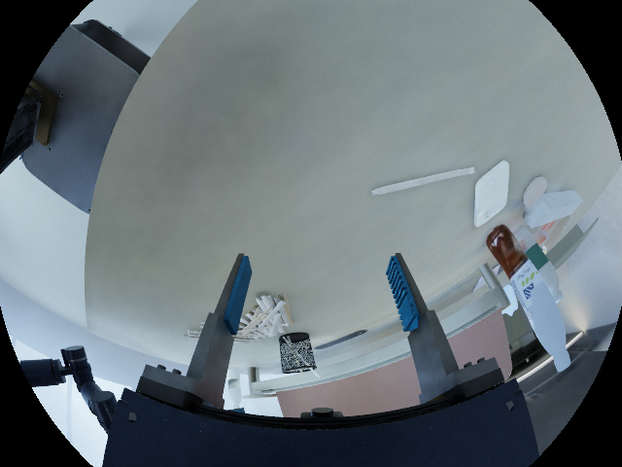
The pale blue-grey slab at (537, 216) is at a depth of 0.277 m.
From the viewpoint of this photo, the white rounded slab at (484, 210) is 0.272 m away.
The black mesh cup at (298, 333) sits 0.519 m from the camera.
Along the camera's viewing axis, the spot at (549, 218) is 0.280 m out.
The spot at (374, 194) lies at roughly 0.223 m from the camera.
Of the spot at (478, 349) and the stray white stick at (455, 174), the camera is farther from the spot at (478, 349).
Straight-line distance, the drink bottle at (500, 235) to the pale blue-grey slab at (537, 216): 0.112 m.
